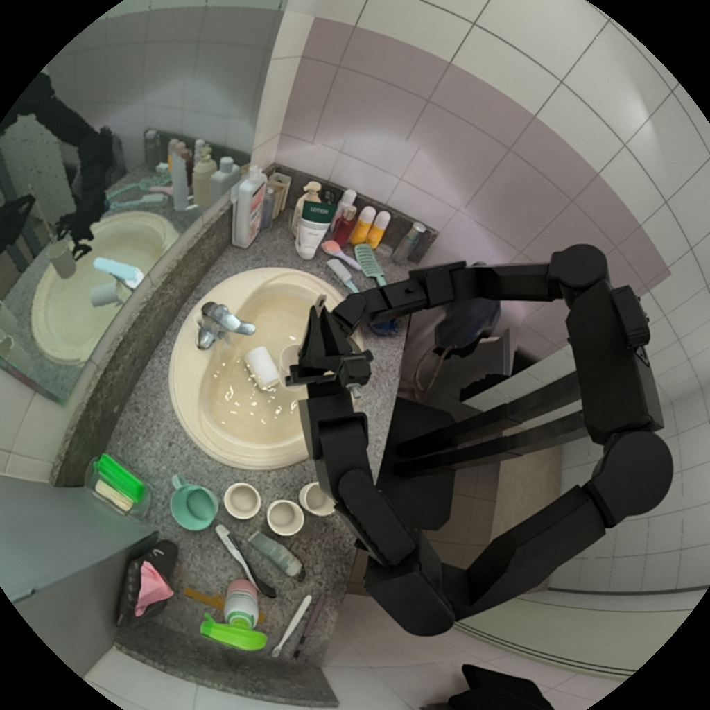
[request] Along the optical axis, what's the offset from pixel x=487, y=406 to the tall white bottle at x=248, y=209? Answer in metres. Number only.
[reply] -1.115
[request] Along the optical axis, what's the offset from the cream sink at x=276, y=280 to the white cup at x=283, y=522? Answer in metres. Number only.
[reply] -0.252
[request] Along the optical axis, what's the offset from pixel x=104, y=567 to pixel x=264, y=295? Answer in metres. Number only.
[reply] 0.583
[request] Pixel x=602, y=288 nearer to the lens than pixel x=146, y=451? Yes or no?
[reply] Yes.
